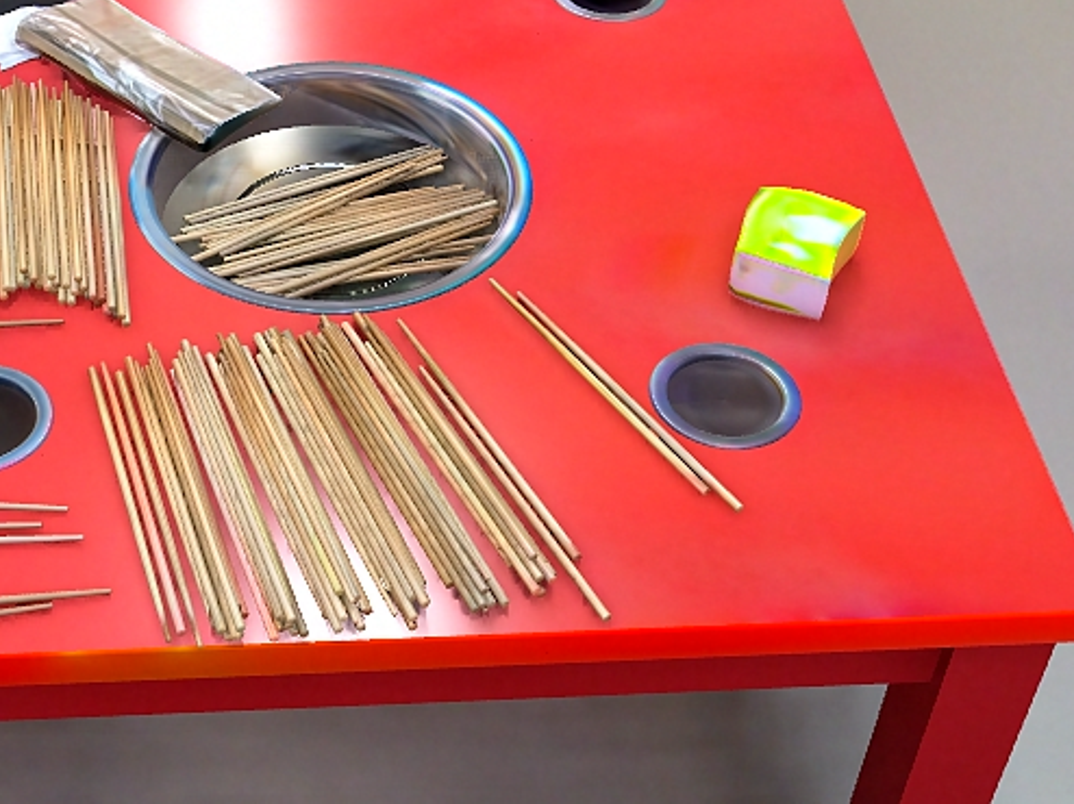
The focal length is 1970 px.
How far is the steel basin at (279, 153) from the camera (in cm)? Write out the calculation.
Real size ≈ 37.4 cm
Opposite edges: (128, 187), (532, 187)
Size in the image = 532 − 128 = 404 px
Depth = focal length × real size / size in the image = 1970 × 37.4 / 404 = 182.4 cm
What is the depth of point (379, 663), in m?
1.46
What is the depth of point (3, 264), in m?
1.72
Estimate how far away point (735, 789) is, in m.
2.22
